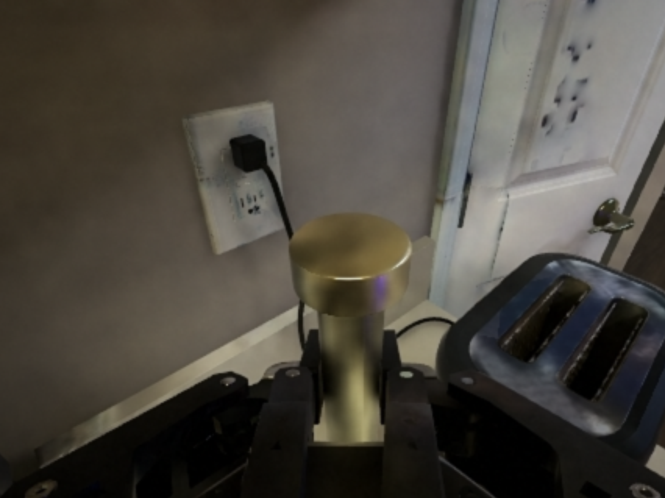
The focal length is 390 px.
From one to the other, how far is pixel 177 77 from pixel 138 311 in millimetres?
191

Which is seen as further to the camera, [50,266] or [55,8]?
[50,266]

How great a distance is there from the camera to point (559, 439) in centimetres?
8.7

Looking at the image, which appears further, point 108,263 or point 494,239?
point 494,239

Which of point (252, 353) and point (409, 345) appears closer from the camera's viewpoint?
point (252, 353)

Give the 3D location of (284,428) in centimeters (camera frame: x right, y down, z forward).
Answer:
(-1.1, 4.1, 8.9)

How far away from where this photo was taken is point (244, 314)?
0.425 m

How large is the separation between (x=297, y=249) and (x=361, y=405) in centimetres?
6.6

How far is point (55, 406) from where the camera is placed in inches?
13.12

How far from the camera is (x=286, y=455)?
81mm

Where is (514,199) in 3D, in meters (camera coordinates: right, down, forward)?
(0.314, -0.086, 0.661)

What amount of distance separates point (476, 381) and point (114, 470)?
0.305 feet

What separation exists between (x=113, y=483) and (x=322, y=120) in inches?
13.81

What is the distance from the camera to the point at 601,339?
0.355 metres

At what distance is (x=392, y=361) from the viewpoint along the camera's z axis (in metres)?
0.135

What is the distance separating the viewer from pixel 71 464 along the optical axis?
0.284 ft

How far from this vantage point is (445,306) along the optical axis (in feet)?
2.448

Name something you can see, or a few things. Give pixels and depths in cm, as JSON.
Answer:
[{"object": "paper towel holder", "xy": [355, 272], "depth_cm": 10.0}]
